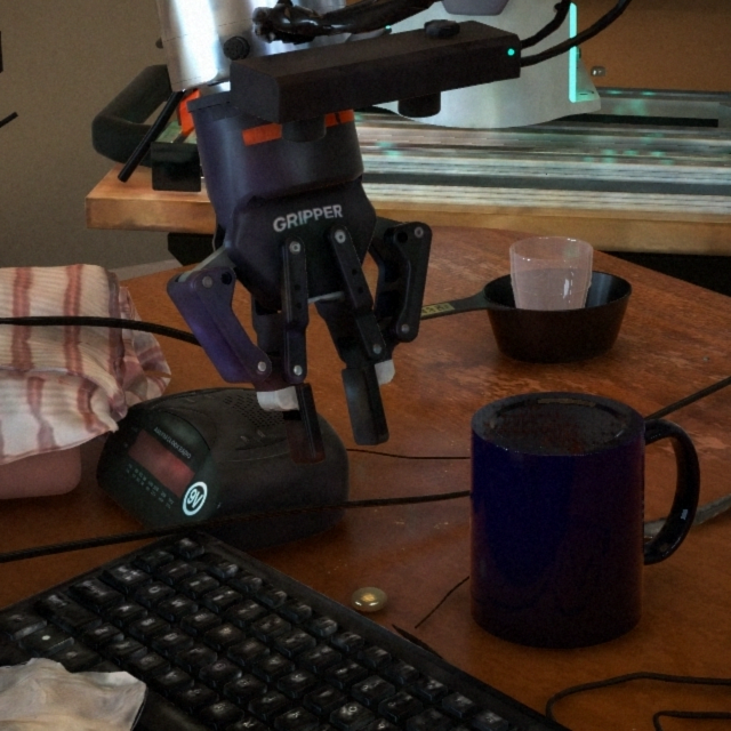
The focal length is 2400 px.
depth of the black measuring cup near (523, 337):
1455 mm
the small shiny ball near (372, 602) → the dark blue mug near (525, 489) length:
109 mm
the usb cable near (682, 679) depth:
1069 mm
real distance the usb cable near (682, 679) to the long black cable near (41, 551):
307 mm
camera depth of the small shiny ball near (372, 602):
1146 mm
